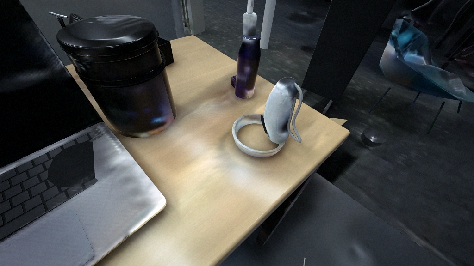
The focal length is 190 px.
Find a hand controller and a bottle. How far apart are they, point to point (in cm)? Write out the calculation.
Hand controller: pixel (283, 102), depth: about 27.8 cm
Bottle: pixel (246, 84), depth: about 41.0 cm
Offset in the image plane: about 7.8 cm
Depth offset = 41.0 - 27.8 = 13.2 cm
Total distance = sqrt(offset in the image plane^2 + depth offset^2) = sqrt(7.8^2 + 13.2^2) = 15.3 cm
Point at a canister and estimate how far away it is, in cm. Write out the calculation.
Pixel: (129, 90)
Opposite edges: (85, 84), (158, 38)
Apparent size = sqrt((158 - 85)^2 + (84 - 38)^2) = 86 px
Physical size: about 12.4 cm
Distance from the camera = focal length * physical size / apparent size = 190 * 12.4 / 86 = 27.4 cm
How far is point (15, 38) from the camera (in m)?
0.28
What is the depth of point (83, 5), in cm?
56.5
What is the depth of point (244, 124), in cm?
37.8
